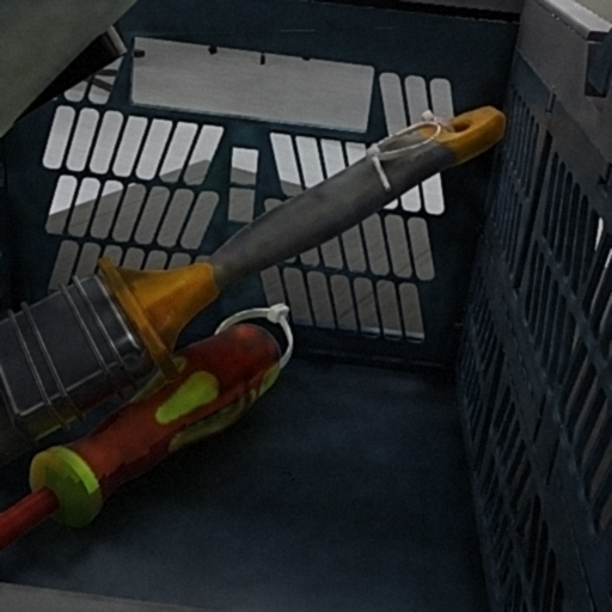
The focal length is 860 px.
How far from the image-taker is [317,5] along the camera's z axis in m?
0.289

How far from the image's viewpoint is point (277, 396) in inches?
12.57

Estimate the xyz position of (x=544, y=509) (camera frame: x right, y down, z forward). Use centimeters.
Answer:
(5.1, 4.4, 18.6)

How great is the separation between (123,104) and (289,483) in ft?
0.482

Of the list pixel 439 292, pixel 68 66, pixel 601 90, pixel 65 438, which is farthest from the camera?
pixel 439 292

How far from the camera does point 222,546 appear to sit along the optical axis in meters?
0.246

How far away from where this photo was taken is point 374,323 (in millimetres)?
387

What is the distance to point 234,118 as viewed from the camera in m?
0.310

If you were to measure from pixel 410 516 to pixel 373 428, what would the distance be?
4.7cm

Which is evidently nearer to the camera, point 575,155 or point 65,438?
point 575,155

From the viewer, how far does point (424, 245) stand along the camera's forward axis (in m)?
0.477

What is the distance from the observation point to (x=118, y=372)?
0.828 ft

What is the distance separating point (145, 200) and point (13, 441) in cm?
11.0

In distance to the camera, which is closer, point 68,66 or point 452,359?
point 68,66

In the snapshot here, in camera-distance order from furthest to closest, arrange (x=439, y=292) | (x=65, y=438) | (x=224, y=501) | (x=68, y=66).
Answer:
(x=439, y=292) > (x=65, y=438) > (x=224, y=501) > (x=68, y=66)

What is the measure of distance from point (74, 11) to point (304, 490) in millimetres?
193

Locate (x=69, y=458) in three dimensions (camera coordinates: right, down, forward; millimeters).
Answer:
(-65, 42, 238)

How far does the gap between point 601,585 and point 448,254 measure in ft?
0.625

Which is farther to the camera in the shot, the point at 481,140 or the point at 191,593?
the point at 481,140

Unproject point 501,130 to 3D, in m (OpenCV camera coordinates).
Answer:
(0.066, -0.059, 0.290)

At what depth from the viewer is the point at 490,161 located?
307 millimetres

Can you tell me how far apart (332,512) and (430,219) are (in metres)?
0.117

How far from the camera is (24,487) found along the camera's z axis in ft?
0.857
